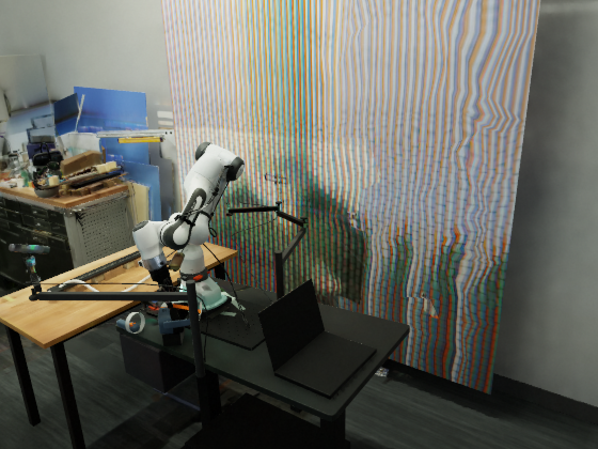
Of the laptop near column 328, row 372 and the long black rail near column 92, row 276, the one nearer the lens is the laptop.
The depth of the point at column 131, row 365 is 224 centimeters.
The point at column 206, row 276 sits 229 centimeters from the camera.
